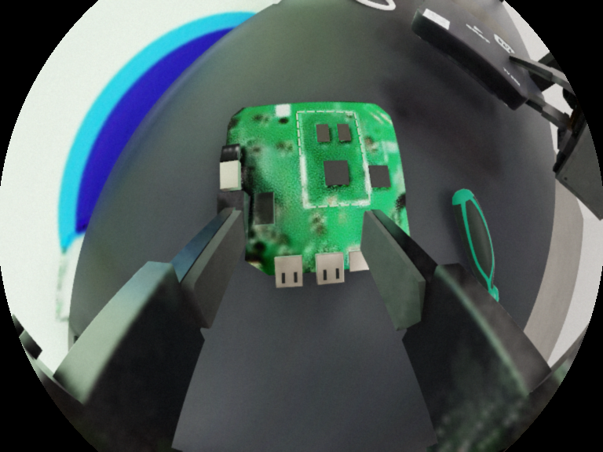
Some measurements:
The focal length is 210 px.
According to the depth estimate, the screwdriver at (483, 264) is 9.4 cm from the camera.
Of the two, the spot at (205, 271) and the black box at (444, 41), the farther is the black box at (444, 41).
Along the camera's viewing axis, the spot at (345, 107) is 11.2 cm out.
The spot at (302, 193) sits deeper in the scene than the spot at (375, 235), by 4.6 cm.
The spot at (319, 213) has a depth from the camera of 10.8 cm.
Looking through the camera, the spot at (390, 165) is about 11.0 cm away.
